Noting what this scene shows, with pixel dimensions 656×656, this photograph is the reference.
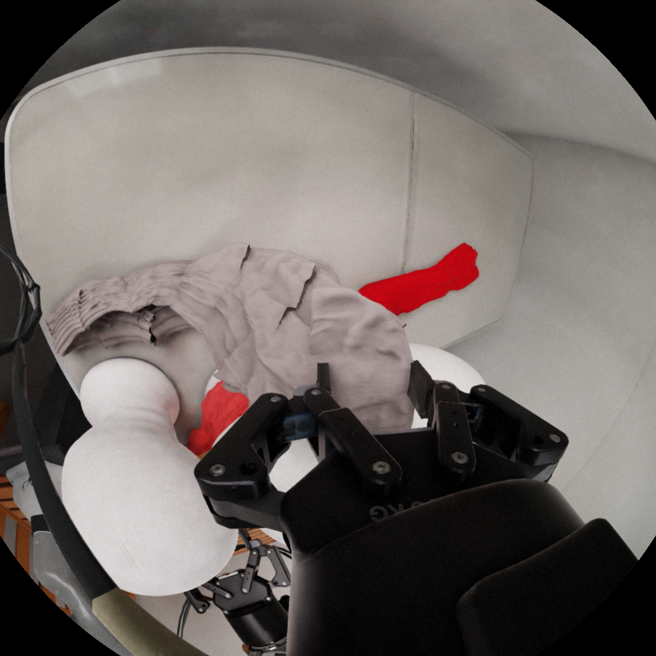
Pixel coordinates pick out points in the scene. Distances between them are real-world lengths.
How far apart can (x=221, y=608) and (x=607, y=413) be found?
5.934 ft

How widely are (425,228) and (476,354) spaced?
61.35 inches

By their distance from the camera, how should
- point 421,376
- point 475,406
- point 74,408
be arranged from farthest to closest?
point 74,408 > point 421,376 > point 475,406

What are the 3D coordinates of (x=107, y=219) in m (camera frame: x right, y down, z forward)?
(-0.248, -0.122, 0.212)

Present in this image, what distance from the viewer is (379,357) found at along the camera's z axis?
6.36 inches

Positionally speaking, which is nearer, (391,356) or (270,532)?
(391,356)

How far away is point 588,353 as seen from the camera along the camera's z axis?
947 millimetres

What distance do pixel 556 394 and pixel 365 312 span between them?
1736mm

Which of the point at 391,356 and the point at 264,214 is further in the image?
the point at 264,214

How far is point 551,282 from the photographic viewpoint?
3.577 ft

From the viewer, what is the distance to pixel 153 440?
20.7cm

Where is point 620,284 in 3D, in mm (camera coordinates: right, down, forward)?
(1409, -208, 716)

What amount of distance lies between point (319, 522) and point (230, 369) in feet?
0.592

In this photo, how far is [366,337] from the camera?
15.8cm

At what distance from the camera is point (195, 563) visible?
13.6 centimetres

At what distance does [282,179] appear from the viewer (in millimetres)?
300

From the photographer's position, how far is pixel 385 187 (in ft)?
1.243

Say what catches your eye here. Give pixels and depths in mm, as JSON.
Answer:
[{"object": "red scarf", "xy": [399, 288], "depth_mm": 475}]
